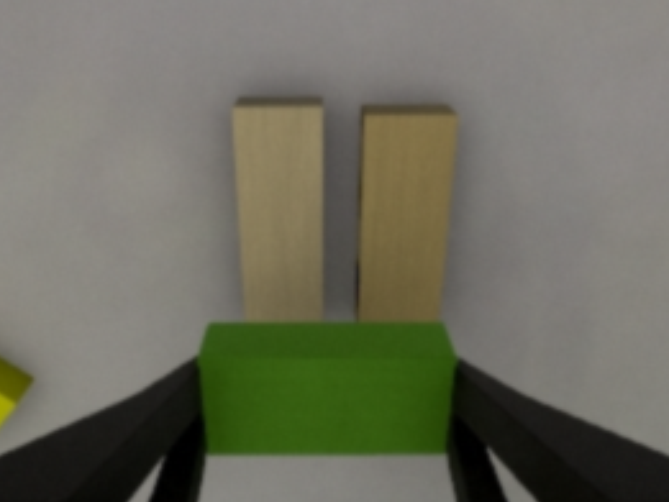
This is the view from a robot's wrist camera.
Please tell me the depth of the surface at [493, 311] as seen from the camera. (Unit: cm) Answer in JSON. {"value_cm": 20.4}
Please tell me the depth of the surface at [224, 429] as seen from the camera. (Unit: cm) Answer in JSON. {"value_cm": 13.6}
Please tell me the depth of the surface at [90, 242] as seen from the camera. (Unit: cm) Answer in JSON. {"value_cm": 19.0}
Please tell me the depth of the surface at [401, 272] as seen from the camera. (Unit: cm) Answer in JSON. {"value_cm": 18.0}
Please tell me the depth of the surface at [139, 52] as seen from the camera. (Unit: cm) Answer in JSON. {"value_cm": 16.7}
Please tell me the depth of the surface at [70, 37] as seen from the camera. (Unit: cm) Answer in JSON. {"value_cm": 16.5}
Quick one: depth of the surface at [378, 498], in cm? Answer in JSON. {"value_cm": 23.9}
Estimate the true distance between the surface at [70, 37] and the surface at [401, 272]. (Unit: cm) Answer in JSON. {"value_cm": 11.5}
